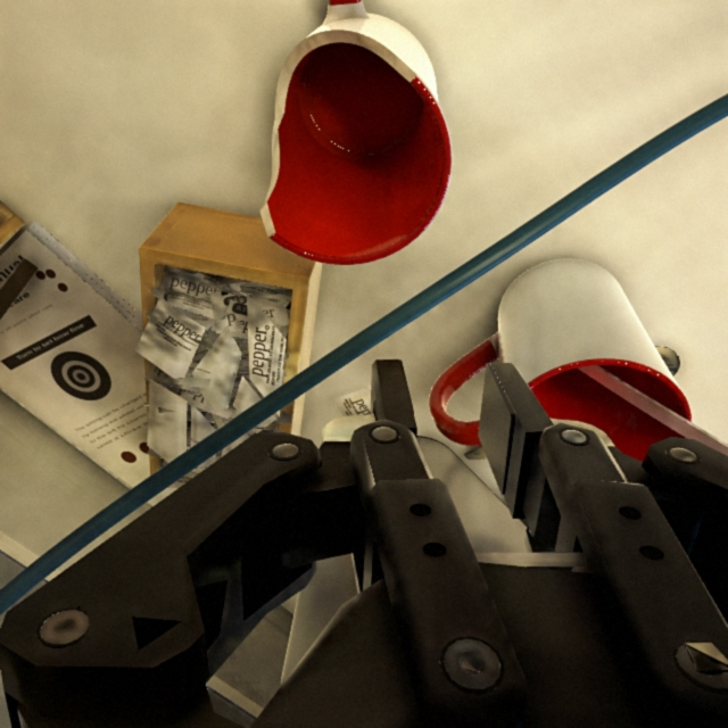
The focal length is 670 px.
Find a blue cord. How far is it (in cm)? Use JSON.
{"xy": [560, 207], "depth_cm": 27.4}
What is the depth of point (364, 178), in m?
0.34
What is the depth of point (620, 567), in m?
0.09
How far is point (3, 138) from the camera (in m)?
0.38
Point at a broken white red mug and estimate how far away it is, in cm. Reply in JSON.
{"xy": [342, 201], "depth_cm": 31.9}
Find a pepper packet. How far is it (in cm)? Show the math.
Location: (170, 356)
Opposite edges: (144, 328), (195, 352)
Apparent size = sqrt((195 - 144)**2 + (352 - 328)**2) = 56 px
Actual size ~ 3.0 cm
Distance from the camera = focal length * actual size / apparent size = 670 * 3.0 / 56 = 35.9 cm
